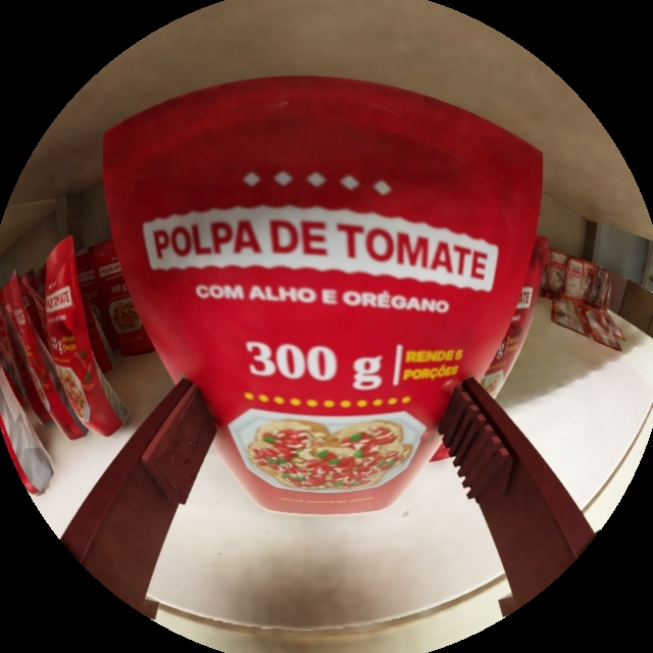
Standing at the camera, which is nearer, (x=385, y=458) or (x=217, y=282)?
(x=217, y=282)

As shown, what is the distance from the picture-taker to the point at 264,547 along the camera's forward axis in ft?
0.31

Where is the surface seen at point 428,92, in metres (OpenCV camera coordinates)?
(0.162, -0.373, 0.216)

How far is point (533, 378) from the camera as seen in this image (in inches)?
8.84

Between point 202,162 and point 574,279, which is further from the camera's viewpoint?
point 574,279

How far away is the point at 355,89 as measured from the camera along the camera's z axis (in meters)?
0.03

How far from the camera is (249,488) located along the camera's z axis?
85 mm

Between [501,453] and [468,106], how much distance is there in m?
0.49

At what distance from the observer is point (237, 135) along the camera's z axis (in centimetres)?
3.4

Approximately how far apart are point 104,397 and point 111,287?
19.1 centimetres

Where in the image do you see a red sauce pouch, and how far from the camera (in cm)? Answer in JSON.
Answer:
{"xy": [336, 240], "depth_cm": 4.3}

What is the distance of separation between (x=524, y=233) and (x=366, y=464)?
83 mm

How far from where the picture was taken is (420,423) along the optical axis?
0.06 meters

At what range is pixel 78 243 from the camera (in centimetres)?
45.1

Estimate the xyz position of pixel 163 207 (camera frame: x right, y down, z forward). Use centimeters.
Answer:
(-3.7, -2.7, 4.0)

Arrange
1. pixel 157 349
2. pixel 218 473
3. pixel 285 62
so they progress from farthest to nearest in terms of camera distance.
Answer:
pixel 285 62
pixel 218 473
pixel 157 349

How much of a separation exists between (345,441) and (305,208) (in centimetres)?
6.0

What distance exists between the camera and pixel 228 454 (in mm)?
75
